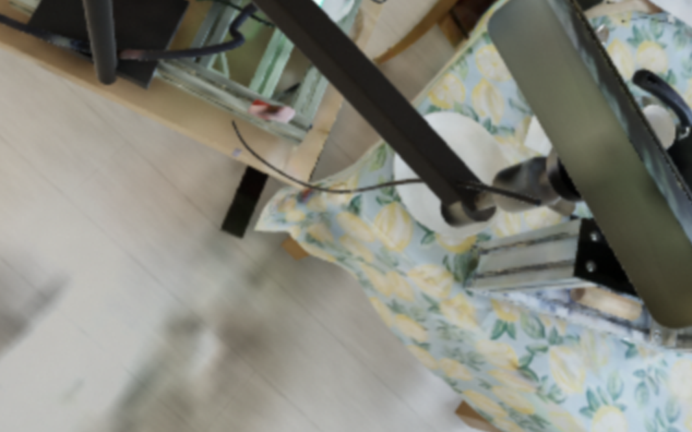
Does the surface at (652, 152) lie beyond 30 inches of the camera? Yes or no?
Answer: no
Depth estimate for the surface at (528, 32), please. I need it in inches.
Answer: 10.3
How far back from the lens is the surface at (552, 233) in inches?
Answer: 31.3
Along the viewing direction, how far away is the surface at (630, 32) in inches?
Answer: 47.8
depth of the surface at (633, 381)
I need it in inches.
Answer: 41.6
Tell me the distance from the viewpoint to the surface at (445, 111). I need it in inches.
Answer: 38.9
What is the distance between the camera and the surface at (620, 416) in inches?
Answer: 40.6
